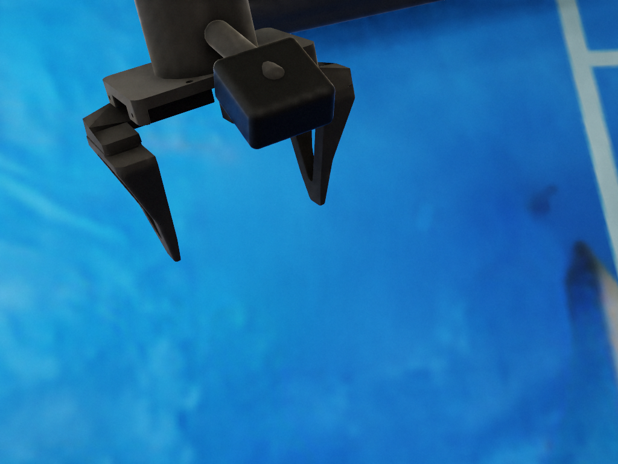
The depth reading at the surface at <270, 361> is 0.71 metres.
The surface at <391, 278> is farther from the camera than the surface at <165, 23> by 0.32 metres.
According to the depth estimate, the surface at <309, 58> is 0.39 metres from the camera.
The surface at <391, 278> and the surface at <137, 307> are 0.21 metres apart.
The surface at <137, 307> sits 0.72 metres from the camera.
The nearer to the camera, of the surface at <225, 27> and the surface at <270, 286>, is the surface at <225, 27>.
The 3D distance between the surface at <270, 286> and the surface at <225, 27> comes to 0.35 metres.
